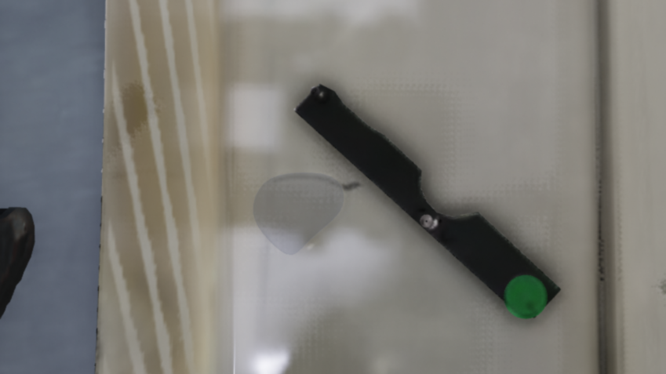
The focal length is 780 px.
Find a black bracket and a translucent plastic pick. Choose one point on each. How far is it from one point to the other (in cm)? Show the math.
Black bracket: pixel (493, 260), depth ≈ 15.5 cm
Translucent plastic pick: pixel (282, 197), depth ≈ 15.6 cm
Gap across the image ≈ 4.4 cm
Depth gap = 15.6 - 15.5 = 0.1 cm
Total distance = sqrt(gap across the image^2 + depth gap^2) = sqrt(4.4^2 + 0.1^2) = 4.4 cm
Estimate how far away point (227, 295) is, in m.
0.157
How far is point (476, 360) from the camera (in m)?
0.157
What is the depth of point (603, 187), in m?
0.157
